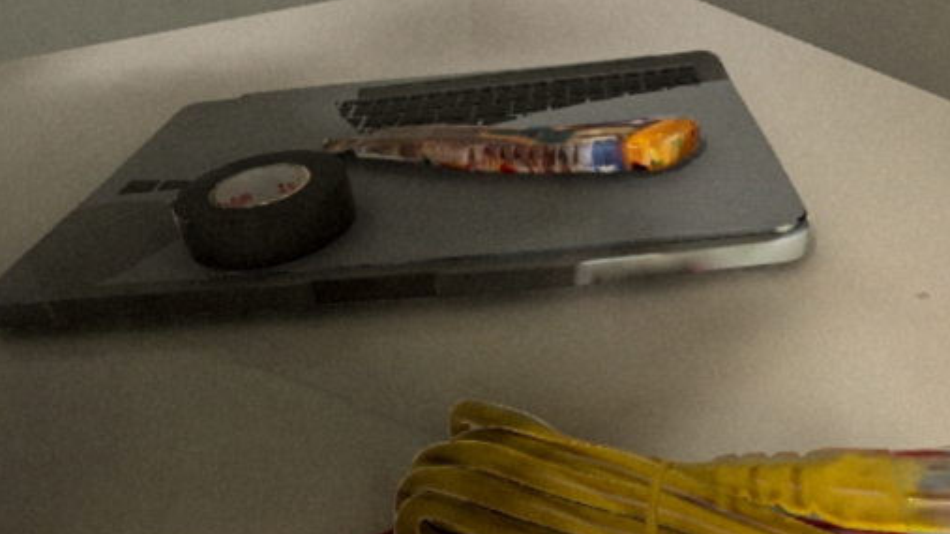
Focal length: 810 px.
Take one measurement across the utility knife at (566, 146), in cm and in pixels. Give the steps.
Actual span ≈ 14.8 cm
Edge pixels: (354, 155), (698, 141)
Span in the image = √((698 − 354)² + (155 − 141)²) = 344 px
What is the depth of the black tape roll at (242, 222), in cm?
29.5
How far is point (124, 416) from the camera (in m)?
0.255
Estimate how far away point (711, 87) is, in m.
0.393
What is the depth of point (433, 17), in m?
0.627
